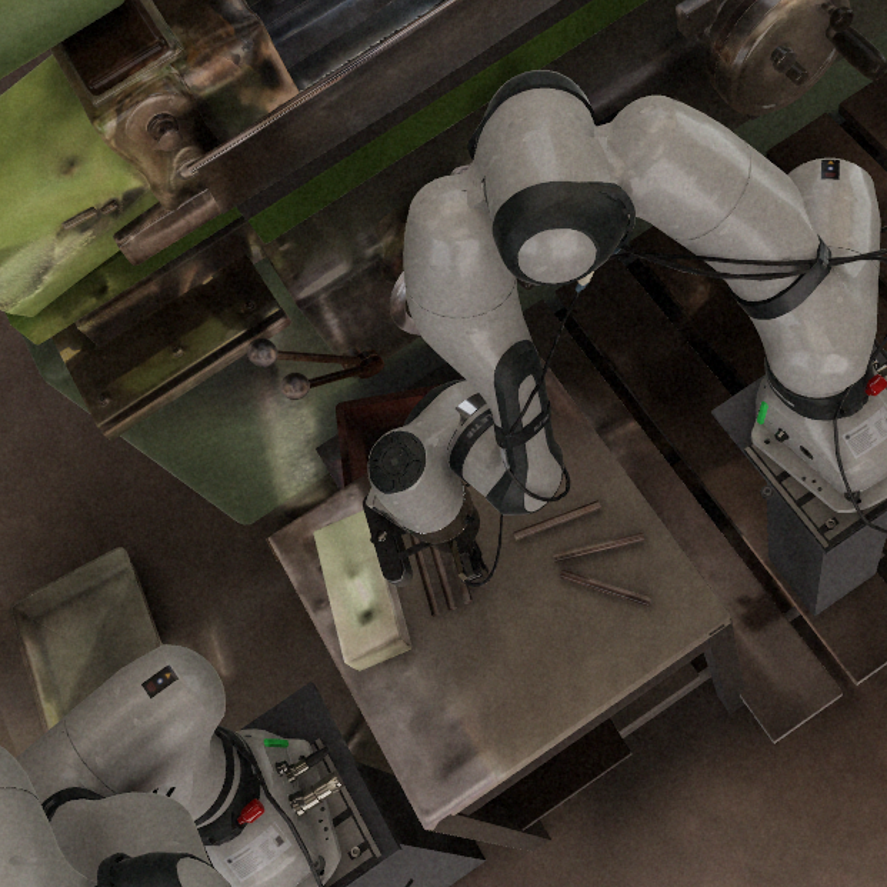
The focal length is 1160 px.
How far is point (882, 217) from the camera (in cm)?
233.2
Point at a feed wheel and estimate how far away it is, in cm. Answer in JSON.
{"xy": [770, 50], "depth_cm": 169.4}
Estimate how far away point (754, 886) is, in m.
2.004
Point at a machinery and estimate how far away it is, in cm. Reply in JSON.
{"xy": [404, 19], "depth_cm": 165.2}
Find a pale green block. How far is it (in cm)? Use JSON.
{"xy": [347, 547], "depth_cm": 156.6}
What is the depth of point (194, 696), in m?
1.097
